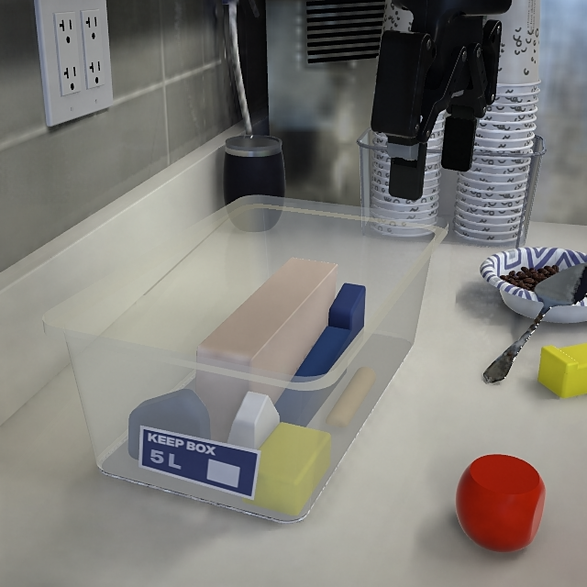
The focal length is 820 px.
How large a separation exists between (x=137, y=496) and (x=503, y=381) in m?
0.33

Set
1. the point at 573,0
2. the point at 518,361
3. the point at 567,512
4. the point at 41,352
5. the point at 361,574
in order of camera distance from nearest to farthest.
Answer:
the point at 361,574, the point at 567,512, the point at 41,352, the point at 518,361, the point at 573,0

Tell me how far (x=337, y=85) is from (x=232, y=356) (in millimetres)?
629

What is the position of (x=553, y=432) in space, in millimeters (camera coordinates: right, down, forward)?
(199, 106, 624)

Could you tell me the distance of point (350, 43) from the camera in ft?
3.53

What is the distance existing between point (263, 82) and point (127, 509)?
0.92 metres

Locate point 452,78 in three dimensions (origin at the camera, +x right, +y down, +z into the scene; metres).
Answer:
(0.098, -0.132, 0.502)

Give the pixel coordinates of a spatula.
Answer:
(573,286)

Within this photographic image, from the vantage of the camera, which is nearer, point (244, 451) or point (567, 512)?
point (244, 451)

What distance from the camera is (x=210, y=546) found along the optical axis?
0.50 meters

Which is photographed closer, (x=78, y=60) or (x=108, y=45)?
(x=78, y=60)

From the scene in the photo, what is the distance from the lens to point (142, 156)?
2.909 ft

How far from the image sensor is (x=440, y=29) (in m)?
0.49

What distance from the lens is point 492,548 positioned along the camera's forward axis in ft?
1.63

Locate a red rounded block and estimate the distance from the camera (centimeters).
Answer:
(492, 502), 48.4 centimeters

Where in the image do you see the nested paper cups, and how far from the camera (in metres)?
[506, 91], 0.943 metres

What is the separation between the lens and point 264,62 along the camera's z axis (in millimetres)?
1309

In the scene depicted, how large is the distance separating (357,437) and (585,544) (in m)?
0.18

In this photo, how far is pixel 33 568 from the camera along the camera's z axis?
0.48 metres

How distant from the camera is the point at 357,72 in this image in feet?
3.58

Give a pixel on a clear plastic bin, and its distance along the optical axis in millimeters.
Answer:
(247, 435), 501 millimeters
